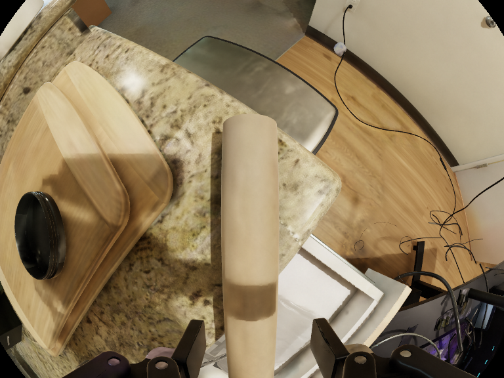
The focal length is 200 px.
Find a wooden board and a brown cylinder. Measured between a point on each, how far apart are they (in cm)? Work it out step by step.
Wooden board: at (78, 81), depth ≈ 17.9 cm
Brown cylinder: at (252, 181), depth ≈ 13.9 cm
Difference across the image ≈ 27.9 cm
Depth difference = 17.9 − 13.9 = 4.0 cm
Straight-line distance = √(difference across the image² + depth difference²) = √(27.9² + 4.0²) = 28.2 cm
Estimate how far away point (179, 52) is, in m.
1.127
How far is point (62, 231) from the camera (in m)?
0.138
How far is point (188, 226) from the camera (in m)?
0.181
